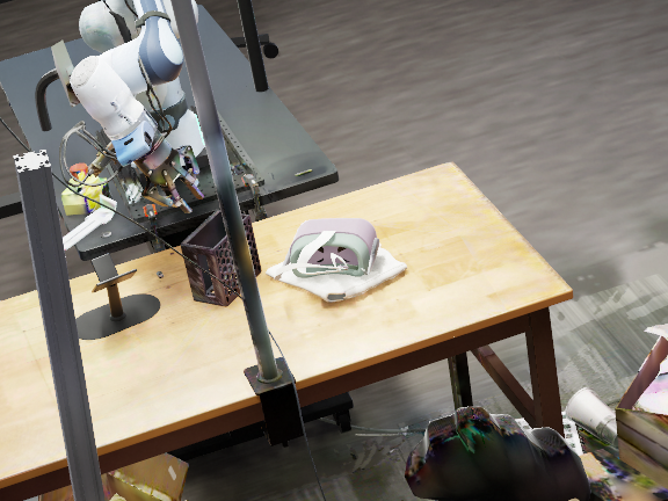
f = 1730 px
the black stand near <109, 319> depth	3.40 metres
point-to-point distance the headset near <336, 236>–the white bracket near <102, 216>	0.69 metres
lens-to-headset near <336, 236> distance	3.36 metres
